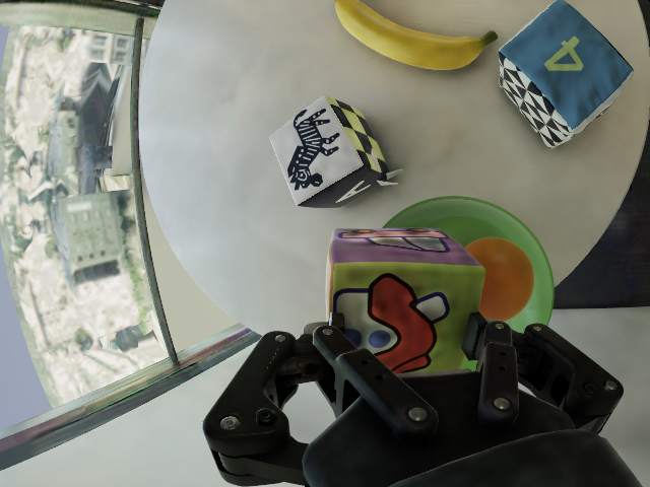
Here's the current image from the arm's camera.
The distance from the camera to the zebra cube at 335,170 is 23.9 centimetres.
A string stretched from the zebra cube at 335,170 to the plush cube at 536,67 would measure 17.6 centimetres.
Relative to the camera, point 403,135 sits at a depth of 28.2 centimetres.
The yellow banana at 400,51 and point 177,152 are 44.6 centimetres apart.
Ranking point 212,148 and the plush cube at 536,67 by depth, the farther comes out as point 212,148.
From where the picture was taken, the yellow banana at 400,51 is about 23.1 centimetres away.
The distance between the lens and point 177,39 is 46.3 centimetres.
